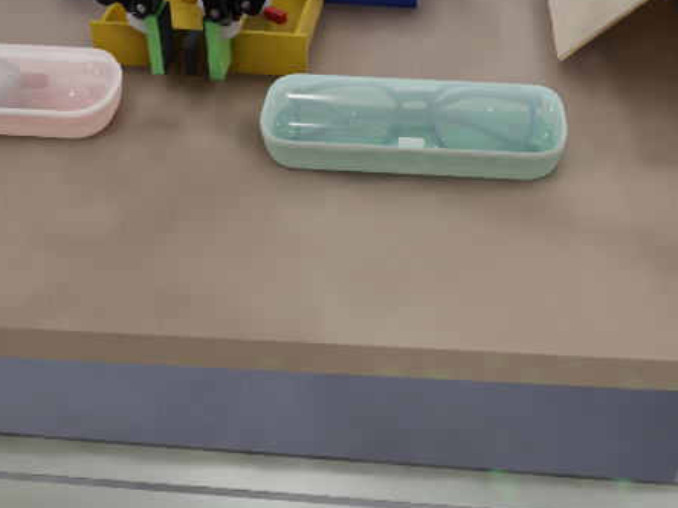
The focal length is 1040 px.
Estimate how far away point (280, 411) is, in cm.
157.4
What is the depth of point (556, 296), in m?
0.481
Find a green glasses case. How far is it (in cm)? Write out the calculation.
Pixel: (379, 124)
Endpoints: (259, 119), (566, 133)
Apparent size = sqrt((566 - 259)^2 + (133 - 119)^2) = 307 px
True size ≈ 15.9 cm
Depth = focal length * true size / apparent size = 1040 * 15.9 / 307 = 53.9 cm
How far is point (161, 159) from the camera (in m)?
0.558
